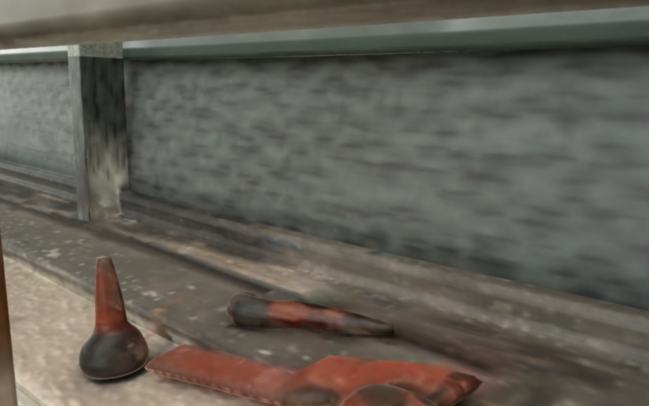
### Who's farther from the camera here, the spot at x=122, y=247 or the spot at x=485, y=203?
The spot at x=122, y=247

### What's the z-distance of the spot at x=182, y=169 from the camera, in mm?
424 mm

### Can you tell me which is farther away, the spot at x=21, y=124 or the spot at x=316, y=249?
The spot at x=21, y=124

